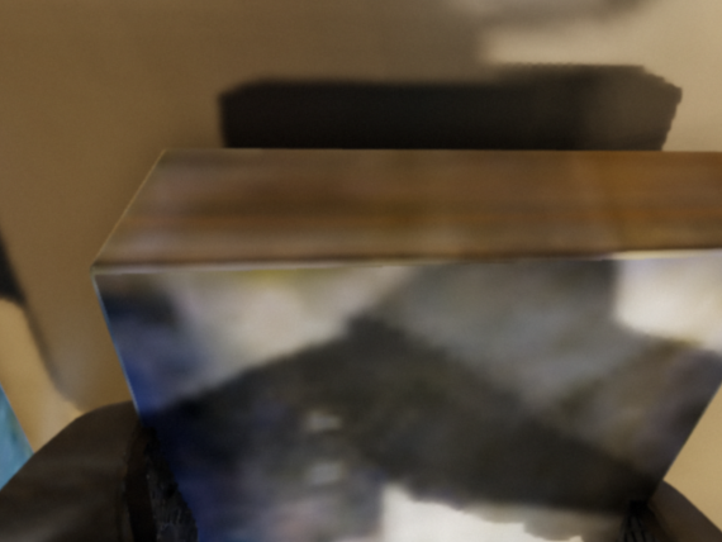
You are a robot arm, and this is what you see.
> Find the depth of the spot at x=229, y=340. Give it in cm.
approximately 7.3 centimeters
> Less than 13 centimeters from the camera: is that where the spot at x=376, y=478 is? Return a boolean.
true
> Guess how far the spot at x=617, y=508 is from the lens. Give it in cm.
approximately 10.0 centimeters
